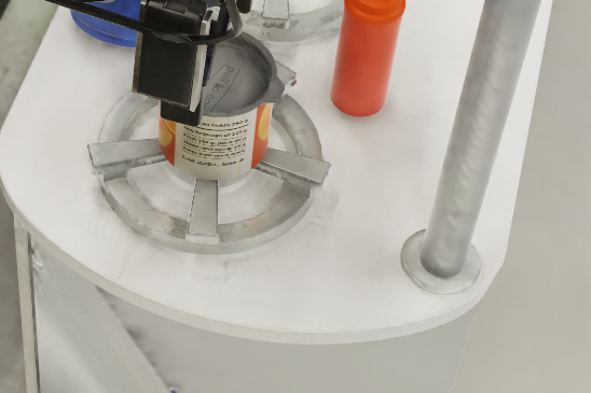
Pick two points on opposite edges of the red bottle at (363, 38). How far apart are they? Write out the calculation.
Real size ≈ 3.4 cm
Endpoints: (338, 35), (396, 44)
Apparent size = √((396 - 338)² + (44 - 35)²) = 59 px
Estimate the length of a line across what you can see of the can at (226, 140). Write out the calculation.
Real size ≈ 6.2 cm
Endpoints: (158, 139), (268, 142)
Apparent size = √((268 - 158)² + (142 - 139)²) = 110 px
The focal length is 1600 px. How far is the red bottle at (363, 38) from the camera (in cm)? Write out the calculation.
Depth = focal length · real size / apparent size = 1600 · 3.4 / 59 = 92.2 cm
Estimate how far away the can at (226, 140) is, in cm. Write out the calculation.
Depth = focal length · real size / apparent size = 1600 · 6.2 / 110 = 90.2 cm
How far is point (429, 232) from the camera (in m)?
0.87
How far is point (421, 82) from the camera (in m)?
0.98
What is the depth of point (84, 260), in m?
0.89
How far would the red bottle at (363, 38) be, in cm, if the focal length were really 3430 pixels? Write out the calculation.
Depth = focal length · real size / apparent size = 3430 · 3.4 / 59 = 197.7 cm
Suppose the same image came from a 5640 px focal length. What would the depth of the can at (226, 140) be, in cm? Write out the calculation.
Depth = focal length · real size / apparent size = 5640 · 6.2 / 110 = 317.9 cm
